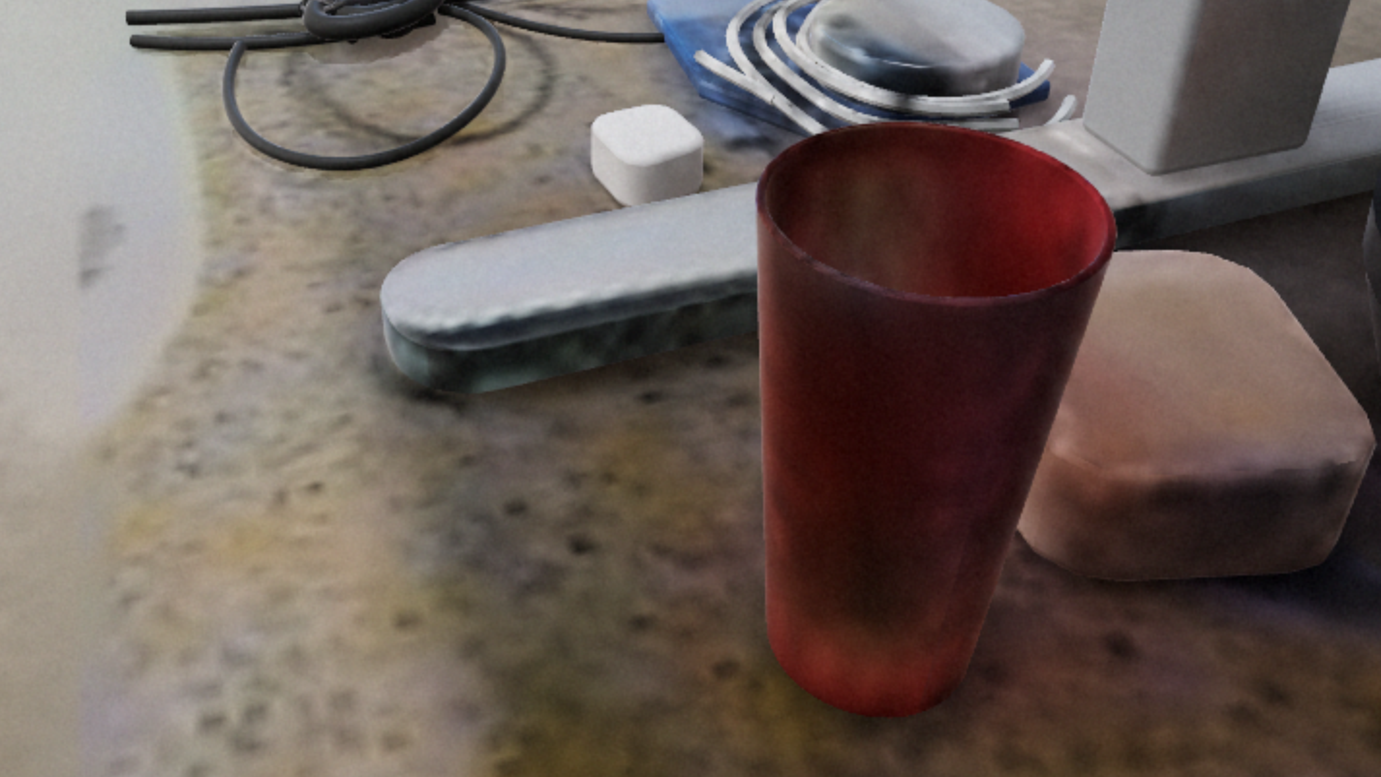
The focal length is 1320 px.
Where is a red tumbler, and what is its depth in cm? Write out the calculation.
Position in the image: (897, 279)
Edge pixels: (779, 664), (967, 127)
Span in the image = √((967 − 779)² + (664 − 127)²) = 569 px
Real span ≈ 15.9 cm
Distance = focal length × real span / span in the image = 1320 × 15.9 / 569 = 36.9 cm
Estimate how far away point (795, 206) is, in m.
0.344
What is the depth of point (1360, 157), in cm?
56.1
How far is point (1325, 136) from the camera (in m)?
0.571
